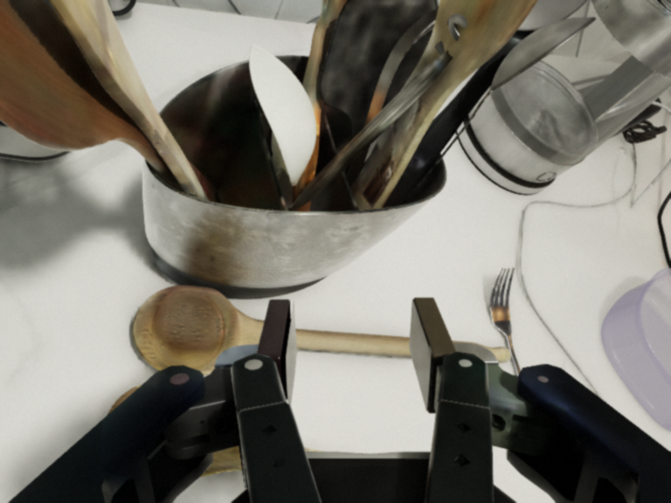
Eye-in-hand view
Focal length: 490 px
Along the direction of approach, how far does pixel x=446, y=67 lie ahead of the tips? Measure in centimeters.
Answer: 11.1cm
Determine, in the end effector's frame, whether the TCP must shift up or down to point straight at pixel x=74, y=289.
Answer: down
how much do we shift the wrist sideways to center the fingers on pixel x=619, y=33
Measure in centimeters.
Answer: 24.8cm to the right
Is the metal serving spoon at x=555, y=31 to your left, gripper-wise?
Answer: no
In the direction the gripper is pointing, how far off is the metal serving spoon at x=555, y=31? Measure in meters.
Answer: 0.142m
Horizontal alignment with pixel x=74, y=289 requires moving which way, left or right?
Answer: left
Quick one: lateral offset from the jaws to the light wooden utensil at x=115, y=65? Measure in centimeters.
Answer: 8.7cm to the left
